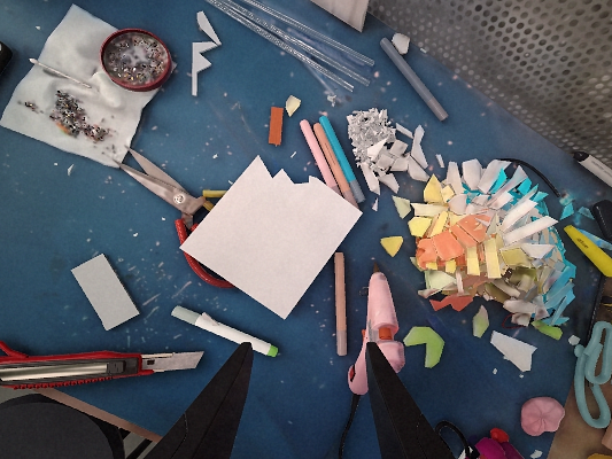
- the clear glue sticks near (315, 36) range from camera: 35.0 cm
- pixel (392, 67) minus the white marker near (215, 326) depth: 6.2 cm
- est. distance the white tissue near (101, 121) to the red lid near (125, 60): 7.7 cm
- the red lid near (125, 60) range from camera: 32.4 cm
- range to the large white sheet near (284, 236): 29.6 cm
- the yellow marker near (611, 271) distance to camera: 33.8 cm
